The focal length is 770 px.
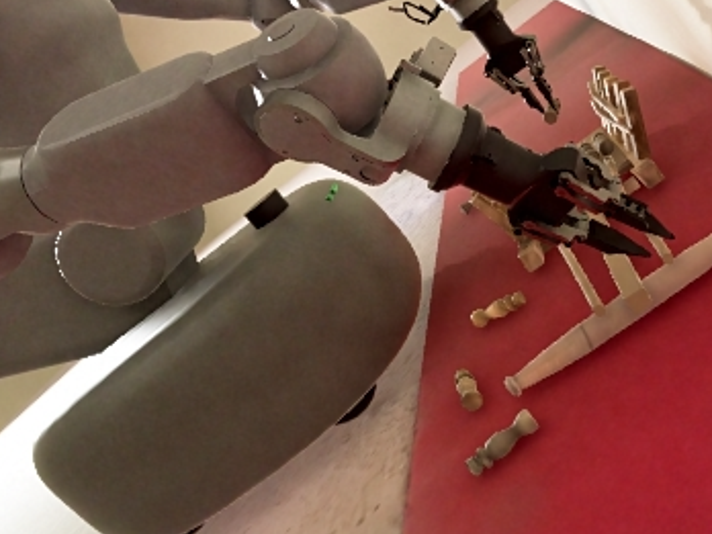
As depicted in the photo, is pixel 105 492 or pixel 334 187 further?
pixel 334 187

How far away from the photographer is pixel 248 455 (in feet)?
3.173

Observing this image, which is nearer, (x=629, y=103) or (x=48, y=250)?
(x=629, y=103)

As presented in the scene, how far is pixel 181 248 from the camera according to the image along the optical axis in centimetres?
115.4

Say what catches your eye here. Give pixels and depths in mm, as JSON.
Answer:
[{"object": "wooden cart", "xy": [637, 299], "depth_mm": 681}]

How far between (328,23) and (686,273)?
1.308 ft

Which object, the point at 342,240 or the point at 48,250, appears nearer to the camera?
the point at 342,240

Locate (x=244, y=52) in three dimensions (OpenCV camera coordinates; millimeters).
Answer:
(-77, -154, 567)

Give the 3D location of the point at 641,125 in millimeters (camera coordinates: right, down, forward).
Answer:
(355, -177, 912)

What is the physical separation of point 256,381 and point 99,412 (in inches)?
7.65

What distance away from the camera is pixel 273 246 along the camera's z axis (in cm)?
99.1

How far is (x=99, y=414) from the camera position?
98.6 centimetres

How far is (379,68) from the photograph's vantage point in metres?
0.561

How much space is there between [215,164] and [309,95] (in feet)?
0.350

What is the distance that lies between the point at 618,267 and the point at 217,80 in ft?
1.392

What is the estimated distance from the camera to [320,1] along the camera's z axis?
1.231 m

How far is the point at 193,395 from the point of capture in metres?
0.947

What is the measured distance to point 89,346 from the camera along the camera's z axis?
3.877ft
